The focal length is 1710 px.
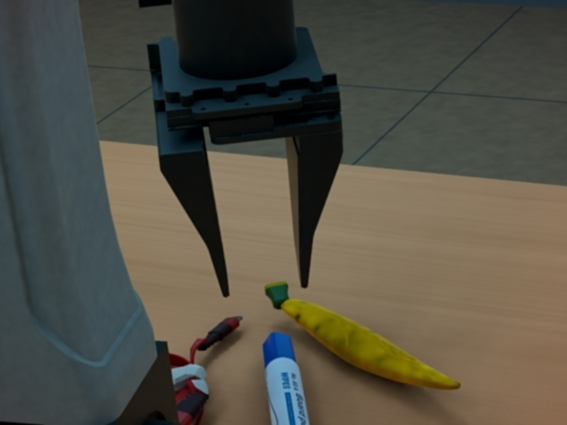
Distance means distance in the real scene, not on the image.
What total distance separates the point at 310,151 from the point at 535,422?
0.595 ft

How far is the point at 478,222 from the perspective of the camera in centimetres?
106.3

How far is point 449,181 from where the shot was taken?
3.698 feet

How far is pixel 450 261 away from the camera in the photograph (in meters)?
1.015

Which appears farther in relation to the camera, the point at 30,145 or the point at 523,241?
the point at 523,241

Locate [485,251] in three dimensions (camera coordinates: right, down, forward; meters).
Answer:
(0.121, 0.023, 1.025)

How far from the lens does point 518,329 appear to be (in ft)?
3.055

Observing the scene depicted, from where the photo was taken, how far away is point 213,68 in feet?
2.593

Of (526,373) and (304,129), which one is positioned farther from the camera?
(526,373)

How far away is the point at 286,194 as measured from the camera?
1.131 m

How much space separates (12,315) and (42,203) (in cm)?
4.5

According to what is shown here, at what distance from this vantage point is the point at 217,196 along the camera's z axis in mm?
1139

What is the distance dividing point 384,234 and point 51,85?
0.529m

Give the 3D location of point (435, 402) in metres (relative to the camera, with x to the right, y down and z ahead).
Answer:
(0.077, 0.096, 0.867)

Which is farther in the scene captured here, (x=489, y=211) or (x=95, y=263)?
(x=489, y=211)

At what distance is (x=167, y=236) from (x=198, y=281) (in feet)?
0.238

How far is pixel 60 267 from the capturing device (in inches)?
22.32
